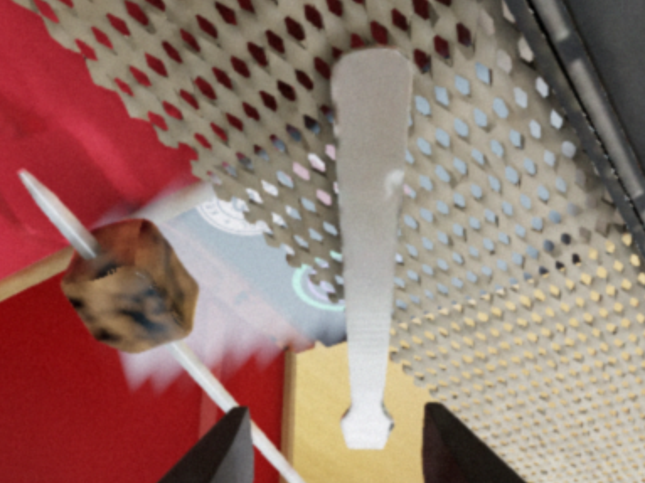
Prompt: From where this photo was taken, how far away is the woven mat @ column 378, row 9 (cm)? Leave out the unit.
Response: 7.5

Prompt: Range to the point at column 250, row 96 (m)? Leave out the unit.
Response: 0.084

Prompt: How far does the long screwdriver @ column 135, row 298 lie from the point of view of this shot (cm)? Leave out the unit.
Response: 10.0

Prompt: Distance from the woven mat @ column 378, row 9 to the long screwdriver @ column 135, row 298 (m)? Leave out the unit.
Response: 0.059

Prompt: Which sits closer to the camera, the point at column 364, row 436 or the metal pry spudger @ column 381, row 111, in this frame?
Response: metal pry spudger @ column 381, row 111

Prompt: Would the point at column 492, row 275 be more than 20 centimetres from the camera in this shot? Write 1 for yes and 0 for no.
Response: 0

